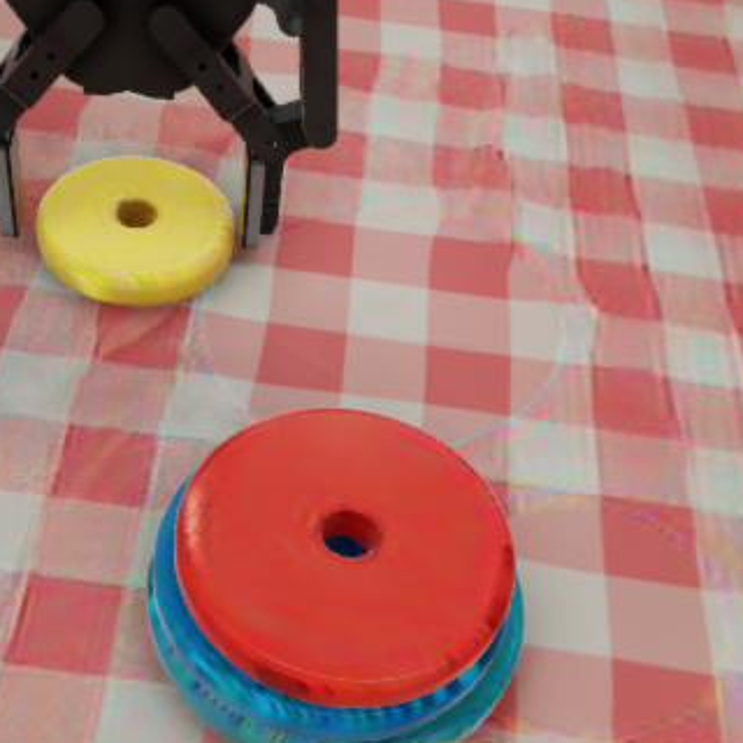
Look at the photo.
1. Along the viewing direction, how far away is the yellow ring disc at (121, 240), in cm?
40.8 cm
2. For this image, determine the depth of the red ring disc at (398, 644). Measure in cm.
28.5 cm
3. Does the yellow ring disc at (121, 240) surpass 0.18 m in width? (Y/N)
N
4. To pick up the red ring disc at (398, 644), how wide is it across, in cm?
9.7 cm
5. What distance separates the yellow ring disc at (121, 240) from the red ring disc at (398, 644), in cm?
21.0 cm
